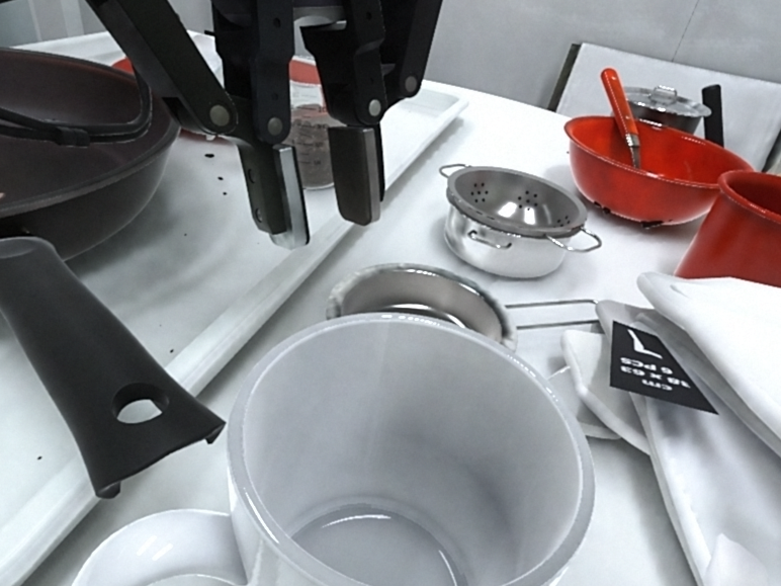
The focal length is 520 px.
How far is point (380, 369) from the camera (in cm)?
15.9
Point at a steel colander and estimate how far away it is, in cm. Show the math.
Position in the image: (557, 211)
Edges: (447, 179), (583, 223)
Size in pixels = sqrt((583 - 447)^2 + (223 - 179)^2) = 143 px
True size: about 9.8 cm
Depth = focal length * true size / size in pixels = 520 * 9.8 / 143 = 35.6 cm
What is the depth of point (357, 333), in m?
0.15
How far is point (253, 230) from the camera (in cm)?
36.4
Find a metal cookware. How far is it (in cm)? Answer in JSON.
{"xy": [675, 102], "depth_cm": 55.8}
